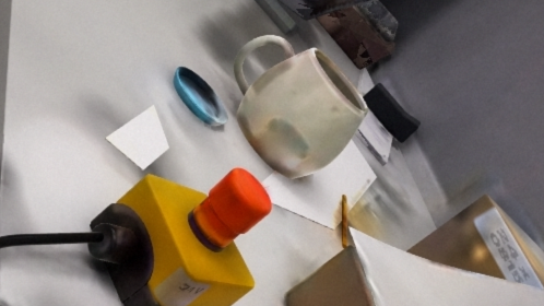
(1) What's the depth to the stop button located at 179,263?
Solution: Roughly 0.596 metres.
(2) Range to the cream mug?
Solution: Roughly 0.964 metres.
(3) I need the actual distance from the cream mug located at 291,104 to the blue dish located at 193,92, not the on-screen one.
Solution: Roughly 0.099 metres.
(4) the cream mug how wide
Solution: Roughly 0.154 metres.
